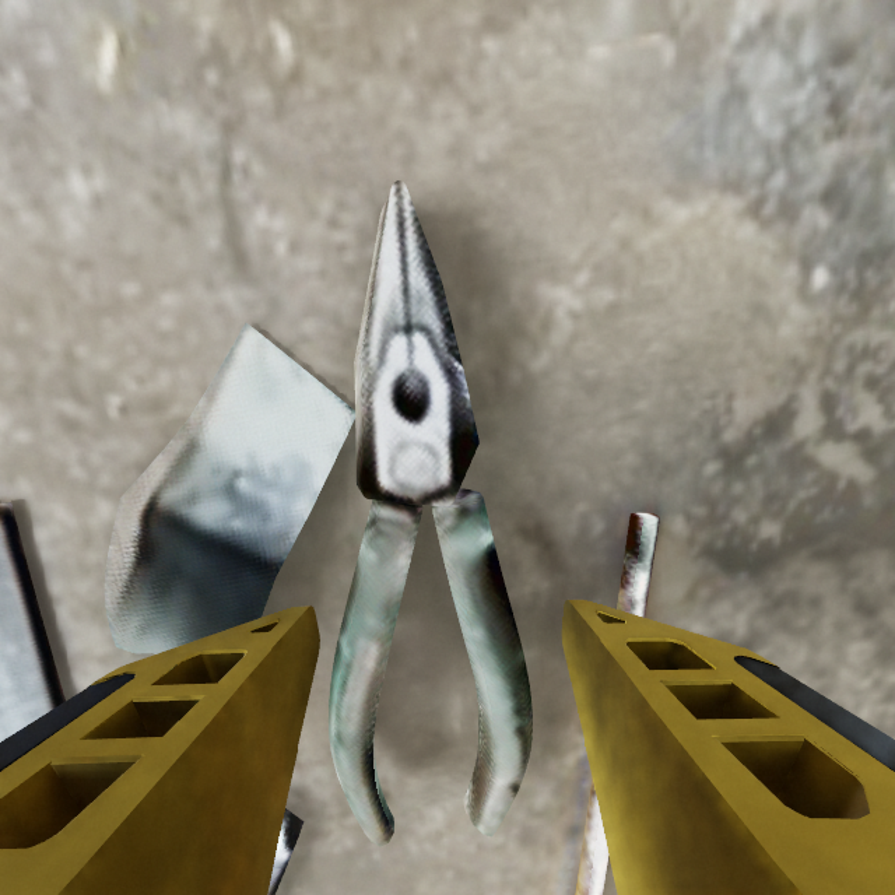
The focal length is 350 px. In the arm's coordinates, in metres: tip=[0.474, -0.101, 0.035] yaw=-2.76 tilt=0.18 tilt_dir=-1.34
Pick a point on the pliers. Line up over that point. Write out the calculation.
Pliers: pixel (428, 403)
Going straight down, the gripper lands at: (440, 589)
Gap right in the picture: about -0.002 m
Gap up in the picture: about 0.055 m
Picture right, in the arm's axes = (cos(yaw), sin(yaw)) = (cos(-2.76), sin(-2.76)) = (-0.928, -0.372)
Picture up, in the arm's axes = (-sin(yaw), cos(yaw)) = (0.372, -0.928)
Move = gap right * picture right + gap up * picture up = -0.002 * (-0.928, -0.372) + 0.055 * (0.372, -0.928) = (0.022, -0.050) m
New position = tip + move = (0.474, -0.101) + (0.022, -0.050) = (0.496, -0.151) m
Length of the move = sqrt(0.022^2 + (-0.050)^2) = 0.055 m
Lined up already (within 0.02 m)? 0.055 >= 0.02, so no
